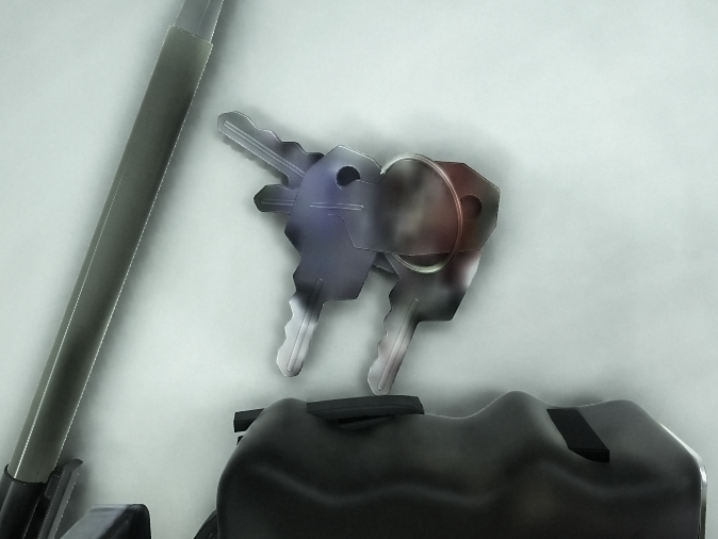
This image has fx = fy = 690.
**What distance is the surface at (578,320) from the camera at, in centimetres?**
12 cm

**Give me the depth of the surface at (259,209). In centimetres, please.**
12 cm

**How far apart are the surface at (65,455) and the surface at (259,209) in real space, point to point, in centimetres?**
6 cm

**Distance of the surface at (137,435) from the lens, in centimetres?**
13 cm

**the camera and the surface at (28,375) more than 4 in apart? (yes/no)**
yes

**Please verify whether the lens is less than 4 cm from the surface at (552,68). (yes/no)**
no

